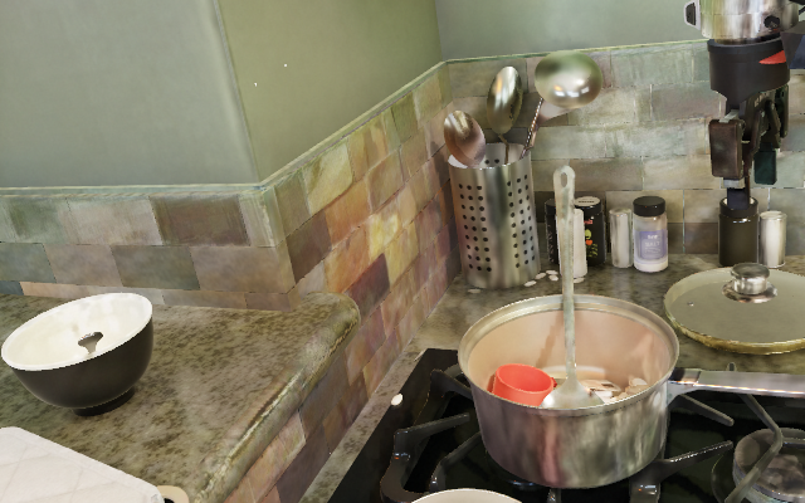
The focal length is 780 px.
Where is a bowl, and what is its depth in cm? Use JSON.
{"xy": [49, 359], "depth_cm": 64.5}
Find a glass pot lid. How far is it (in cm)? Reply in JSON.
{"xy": [708, 303], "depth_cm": 91.4}
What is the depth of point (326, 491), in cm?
75.6
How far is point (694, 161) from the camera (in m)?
1.049
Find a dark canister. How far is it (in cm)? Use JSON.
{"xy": [737, 243], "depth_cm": 102.1}
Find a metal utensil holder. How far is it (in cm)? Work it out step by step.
Pixel: (497, 210)
Endpoints: (455, 219), (535, 212)
Apparent size = √((535 − 455)² + (219 − 212)²) = 80 px
Real size ≈ 11.1 cm
Depth = focal length × real size / apparent size = 780 × 11.1 / 80 = 108.2 cm
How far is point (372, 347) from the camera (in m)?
0.894
